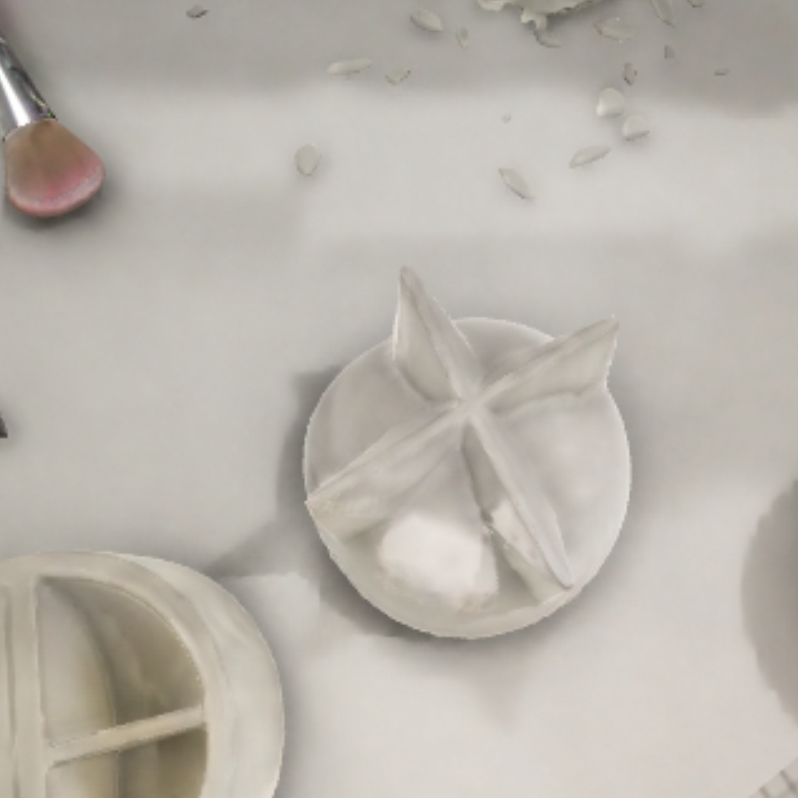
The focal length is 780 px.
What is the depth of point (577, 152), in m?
0.250
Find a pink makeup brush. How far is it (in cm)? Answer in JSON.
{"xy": [71, 167], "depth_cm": 23.1}
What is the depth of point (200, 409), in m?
0.219
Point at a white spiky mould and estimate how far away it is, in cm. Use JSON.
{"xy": [466, 416], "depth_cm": 16.4}
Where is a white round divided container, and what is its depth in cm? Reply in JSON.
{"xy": [46, 713], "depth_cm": 15.9}
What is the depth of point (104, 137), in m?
0.248
